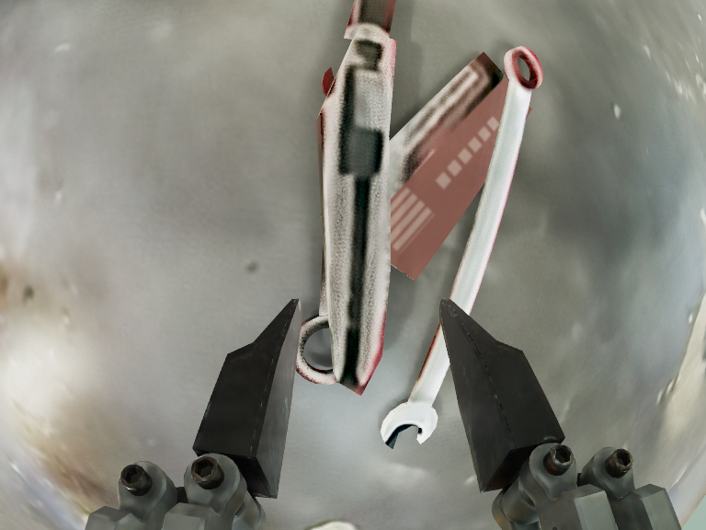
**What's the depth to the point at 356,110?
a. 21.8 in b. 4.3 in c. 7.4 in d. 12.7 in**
b. 4.3 in

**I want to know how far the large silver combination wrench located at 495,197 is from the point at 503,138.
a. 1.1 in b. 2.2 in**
a. 1.1 in

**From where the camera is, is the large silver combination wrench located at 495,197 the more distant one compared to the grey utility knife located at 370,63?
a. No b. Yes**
b. Yes

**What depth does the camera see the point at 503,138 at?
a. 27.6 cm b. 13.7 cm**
b. 13.7 cm

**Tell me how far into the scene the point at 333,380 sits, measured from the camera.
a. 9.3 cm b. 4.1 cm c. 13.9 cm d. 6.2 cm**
c. 13.9 cm

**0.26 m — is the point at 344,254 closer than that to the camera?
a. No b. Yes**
b. Yes

